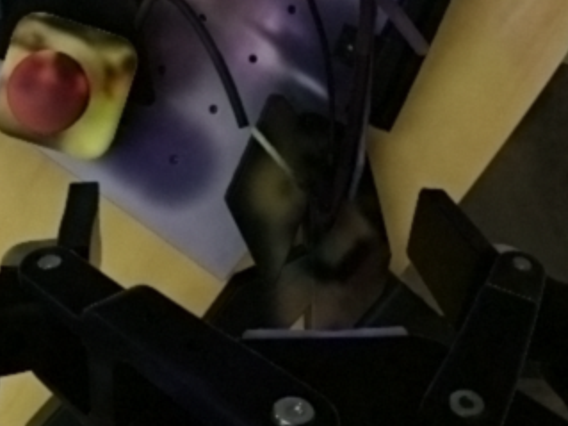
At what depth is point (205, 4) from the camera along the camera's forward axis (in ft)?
1.171

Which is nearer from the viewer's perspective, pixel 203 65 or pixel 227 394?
pixel 227 394

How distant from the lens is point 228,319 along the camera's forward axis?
0.396 meters

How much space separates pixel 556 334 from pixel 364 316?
288mm

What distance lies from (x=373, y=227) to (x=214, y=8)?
17.1 cm

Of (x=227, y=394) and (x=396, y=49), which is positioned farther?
(x=396, y=49)

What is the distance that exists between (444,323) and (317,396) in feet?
1.028

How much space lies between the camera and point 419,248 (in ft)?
0.549

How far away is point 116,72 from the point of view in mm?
308

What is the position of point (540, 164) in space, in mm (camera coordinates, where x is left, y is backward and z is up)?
(-675, -1510, 130)

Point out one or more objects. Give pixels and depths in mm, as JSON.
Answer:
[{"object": "stop button", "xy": [47, 106], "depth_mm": 265}]

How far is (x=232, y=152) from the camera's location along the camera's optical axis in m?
0.383

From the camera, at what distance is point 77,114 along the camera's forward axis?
271mm

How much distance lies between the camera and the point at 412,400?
9.1 centimetres

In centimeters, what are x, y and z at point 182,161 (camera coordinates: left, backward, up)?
(6.3, -37.8, 3.3)

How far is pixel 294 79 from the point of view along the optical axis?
380 mm

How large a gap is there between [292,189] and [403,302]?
0.109m
